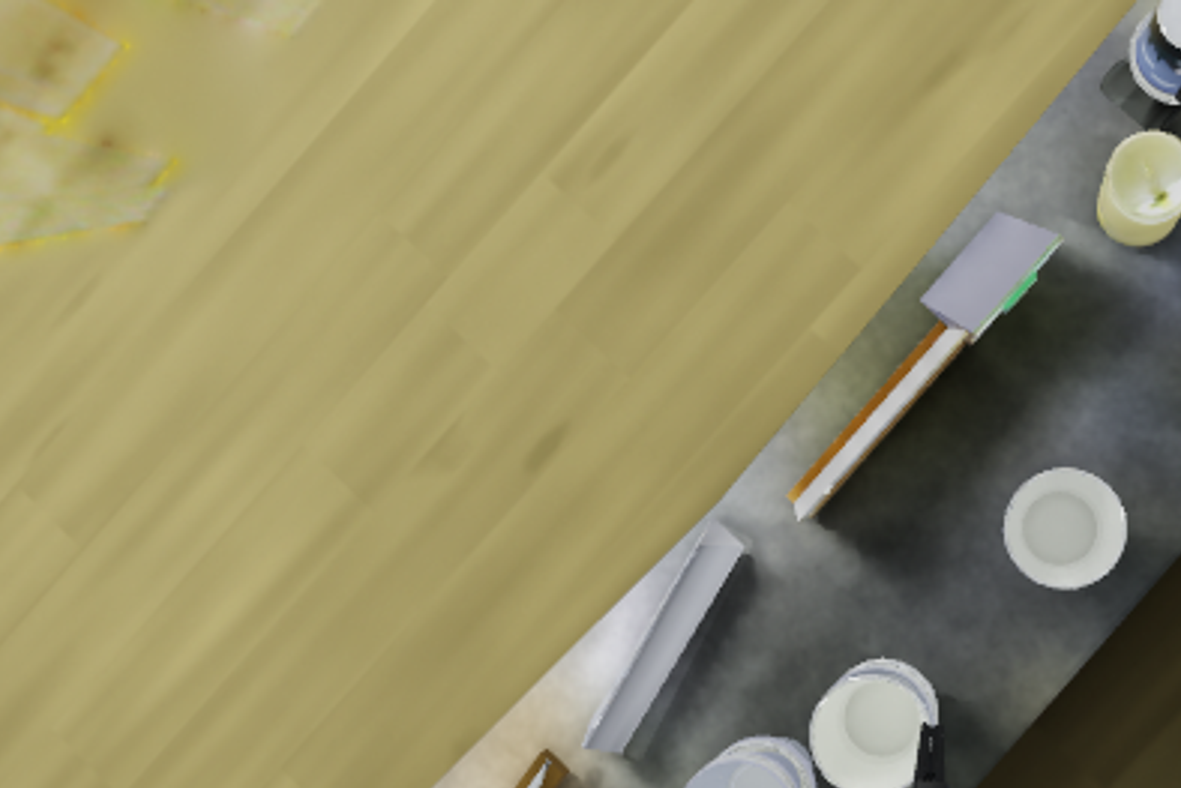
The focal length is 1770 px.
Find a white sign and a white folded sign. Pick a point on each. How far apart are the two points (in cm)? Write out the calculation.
White sign: pixel (547, 762), depth ≈ 161.3 cm
White folded sign: pixel (720, 549), depth ≈ 159.1 cm
Offset across the image ≈ 25.2 cm
Depth offset = 161.3 - 159.1 = 2.2 cm
Distance = √(offset across the image² + depth offset²) = √(25.2² + 2.2²) = 25.3 cm
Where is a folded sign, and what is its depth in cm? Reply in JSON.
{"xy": [975, 286], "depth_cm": 152.5}
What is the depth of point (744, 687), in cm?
162.7
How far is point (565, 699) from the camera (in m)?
1.650
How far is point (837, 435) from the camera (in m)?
1.621
